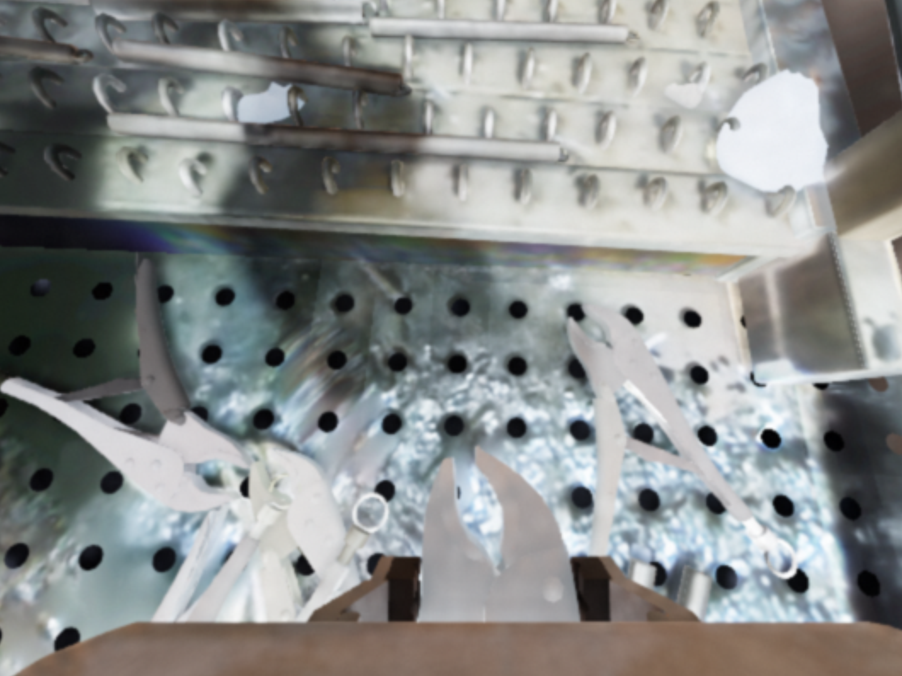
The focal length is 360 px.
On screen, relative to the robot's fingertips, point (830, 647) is lower.
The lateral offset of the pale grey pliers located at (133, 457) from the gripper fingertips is 25.8 cm left.
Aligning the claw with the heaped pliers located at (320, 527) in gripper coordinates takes 11.8 cm left and 3.9 cm down.
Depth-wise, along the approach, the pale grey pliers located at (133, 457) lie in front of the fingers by 12.6 cm.
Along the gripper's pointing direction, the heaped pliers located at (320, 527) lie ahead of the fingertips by 12.5 cm.
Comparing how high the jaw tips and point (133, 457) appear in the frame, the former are lower.
